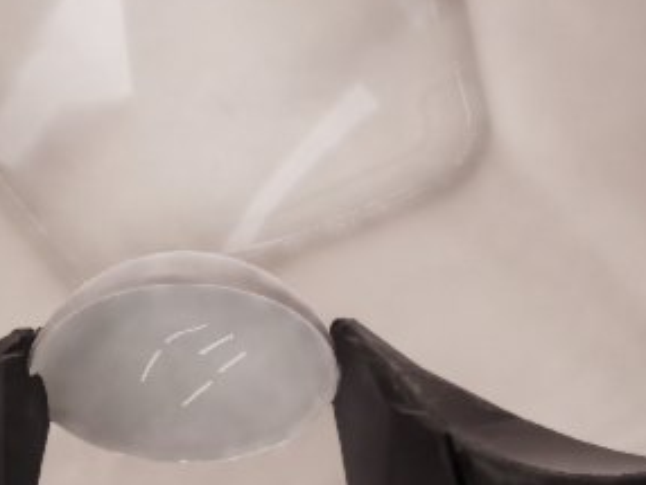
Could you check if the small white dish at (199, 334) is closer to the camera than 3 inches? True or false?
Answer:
false
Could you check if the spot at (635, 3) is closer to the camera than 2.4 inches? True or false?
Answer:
false
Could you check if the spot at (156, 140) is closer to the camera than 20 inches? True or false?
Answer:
true
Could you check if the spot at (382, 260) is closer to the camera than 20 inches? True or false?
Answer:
true
